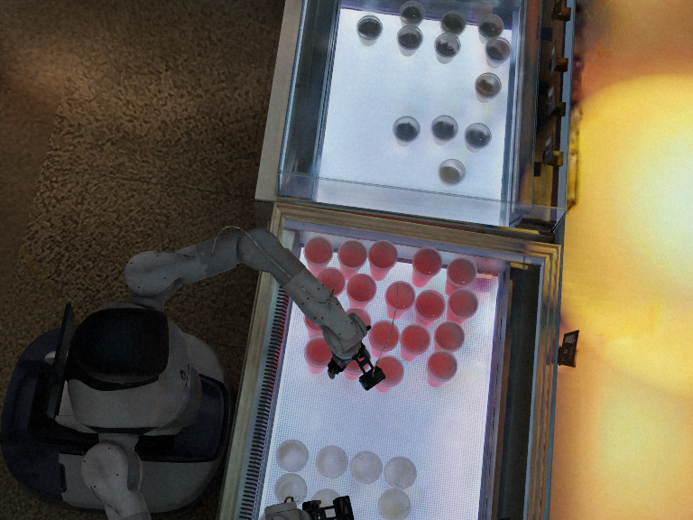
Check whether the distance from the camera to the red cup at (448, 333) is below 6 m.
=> yes
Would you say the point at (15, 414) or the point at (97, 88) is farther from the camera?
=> the point at (97, 88)
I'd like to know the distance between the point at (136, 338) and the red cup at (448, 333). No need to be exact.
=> approximately 1.1 m
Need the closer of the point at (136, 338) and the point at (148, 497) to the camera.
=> the point at (136, 338)
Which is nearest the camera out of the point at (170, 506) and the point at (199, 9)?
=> the point at (170, 506)
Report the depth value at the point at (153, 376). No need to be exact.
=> approximately 2.1 m
